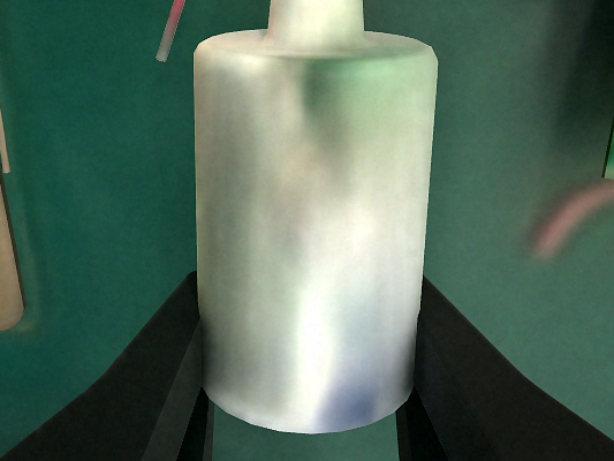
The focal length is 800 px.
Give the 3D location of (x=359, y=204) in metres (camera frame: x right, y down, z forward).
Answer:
(0.005, -0.003, 0.079)

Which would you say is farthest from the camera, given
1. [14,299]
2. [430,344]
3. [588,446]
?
[14,299]

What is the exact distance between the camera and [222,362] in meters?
0.089

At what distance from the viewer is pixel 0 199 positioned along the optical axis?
15.6 cm

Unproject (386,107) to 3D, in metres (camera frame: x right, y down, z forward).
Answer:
(0.008, -0.012, 0.077)

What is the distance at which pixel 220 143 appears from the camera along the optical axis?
81 mm

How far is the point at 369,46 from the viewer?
0.083 meters

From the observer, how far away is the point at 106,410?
7.1 cm

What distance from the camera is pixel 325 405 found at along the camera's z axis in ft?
0.285

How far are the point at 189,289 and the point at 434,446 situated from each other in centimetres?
3.6

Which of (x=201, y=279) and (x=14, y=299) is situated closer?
(x=201, y=279)

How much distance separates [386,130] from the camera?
78 mm

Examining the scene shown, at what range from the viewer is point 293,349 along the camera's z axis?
8.4 cm

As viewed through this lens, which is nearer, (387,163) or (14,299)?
(387,163)

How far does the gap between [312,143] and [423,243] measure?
0.021 metres

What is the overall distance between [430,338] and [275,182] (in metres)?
0.025
